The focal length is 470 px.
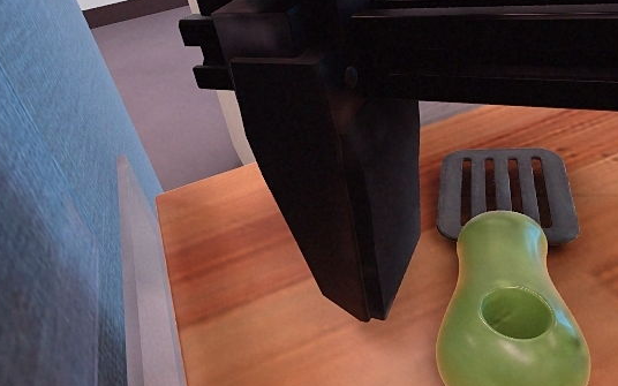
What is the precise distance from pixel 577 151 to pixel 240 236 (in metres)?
0.103

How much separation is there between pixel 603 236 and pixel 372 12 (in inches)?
3.47

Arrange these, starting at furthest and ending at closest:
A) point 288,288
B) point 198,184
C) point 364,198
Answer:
1. point 198,184
2. point 288,288
3. point 364,198

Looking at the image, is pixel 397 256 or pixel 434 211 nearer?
pixel 397 256

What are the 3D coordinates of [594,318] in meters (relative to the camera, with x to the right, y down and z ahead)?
(0.058, 0.025, 0.092)

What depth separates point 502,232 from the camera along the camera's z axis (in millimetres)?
91

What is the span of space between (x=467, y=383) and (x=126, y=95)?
1843 millimetres

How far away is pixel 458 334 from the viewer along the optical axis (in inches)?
2.84

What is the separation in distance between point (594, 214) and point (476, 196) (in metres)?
0.029

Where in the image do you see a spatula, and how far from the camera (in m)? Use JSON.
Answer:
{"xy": [525, 375], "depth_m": 0.066}

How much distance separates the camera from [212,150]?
1.287 metres

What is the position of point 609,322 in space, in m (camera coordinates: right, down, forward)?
(0.060, 0.026, 0.090)

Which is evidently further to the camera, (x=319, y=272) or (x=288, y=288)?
(x=288, y=288)

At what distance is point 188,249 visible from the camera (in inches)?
5.24

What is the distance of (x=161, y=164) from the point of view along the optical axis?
1272 millimetres

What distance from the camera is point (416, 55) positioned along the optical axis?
57 millimetres

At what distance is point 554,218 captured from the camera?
0.364 ft

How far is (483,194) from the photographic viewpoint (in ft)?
0.403
